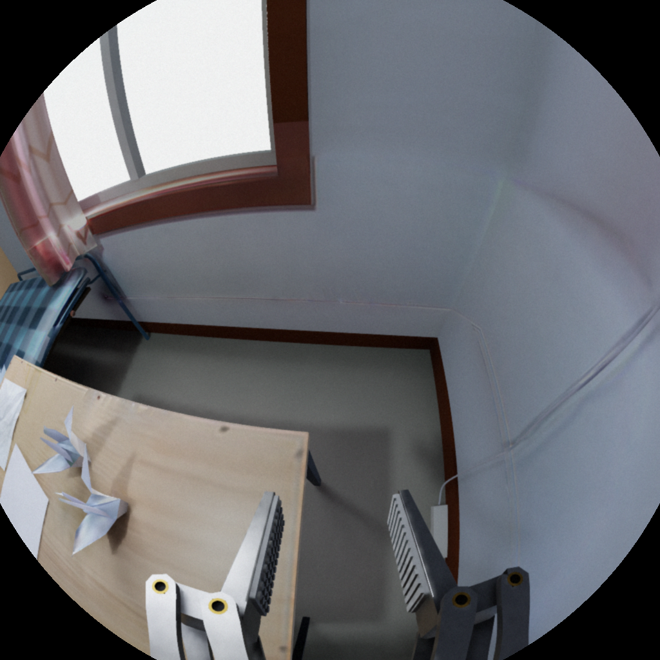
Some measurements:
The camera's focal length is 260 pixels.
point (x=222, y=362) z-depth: 1127 mm
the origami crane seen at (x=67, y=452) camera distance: 197 mm
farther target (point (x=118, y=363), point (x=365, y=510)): point (x=118, y=363)
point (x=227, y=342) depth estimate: 1198 mm
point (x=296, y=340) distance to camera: 1182 mm
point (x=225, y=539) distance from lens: 202 mm
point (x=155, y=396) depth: 998 mm
